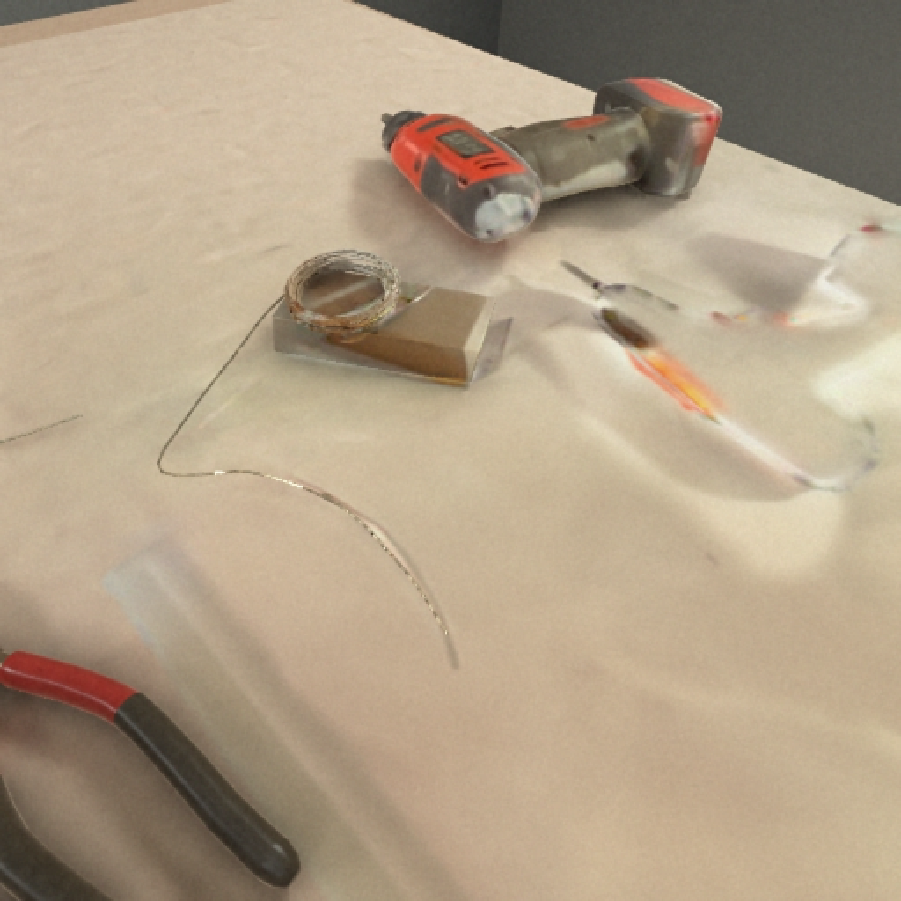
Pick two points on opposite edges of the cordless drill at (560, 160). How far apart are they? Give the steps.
Physical size ≈ 19.1 cm
Edge pixels: (410, 181), (714, 139)
Apparent size = √((714 - 410)² + (181 - 139)²) = 307 px
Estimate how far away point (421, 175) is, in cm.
35.0
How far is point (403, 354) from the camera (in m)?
0.27
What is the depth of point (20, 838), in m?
0.15
